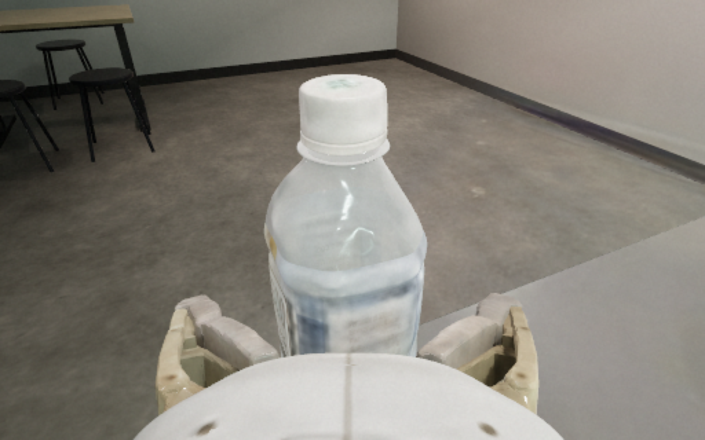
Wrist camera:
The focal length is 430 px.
What's nearer the camera in this picture, point (221, 266) or point (369, 336)?
=> point (369, 336)
What's the depth to point (490, 231) in metres?
=> 1.96 meters
Does the plastic bottle seen at (375, 294) fall at a range of less than 0.08 meters from the camera? Return a boolean.
=> false
Could you check which is nearer to the camera, point (369, 420) or point (467, 255)?
=> point (369, 420)
What's the camera's distance to point (84, 411) in metres?
=> 1.21 meters
